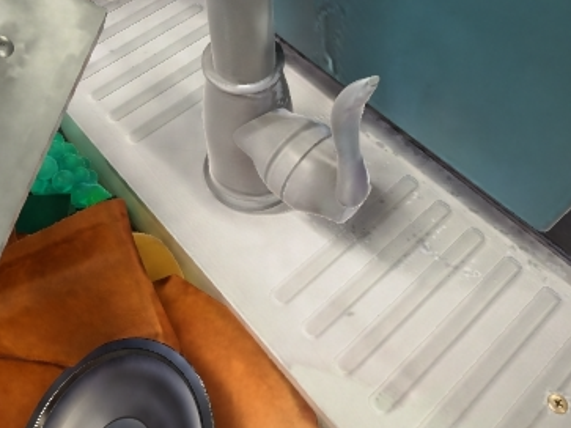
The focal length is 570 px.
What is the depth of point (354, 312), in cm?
22.9
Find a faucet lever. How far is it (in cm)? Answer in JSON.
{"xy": [299, 162], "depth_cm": 20.1}
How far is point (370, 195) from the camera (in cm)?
26.0
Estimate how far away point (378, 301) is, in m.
0.232
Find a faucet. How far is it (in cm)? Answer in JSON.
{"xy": [224, 114], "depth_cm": 21.5}
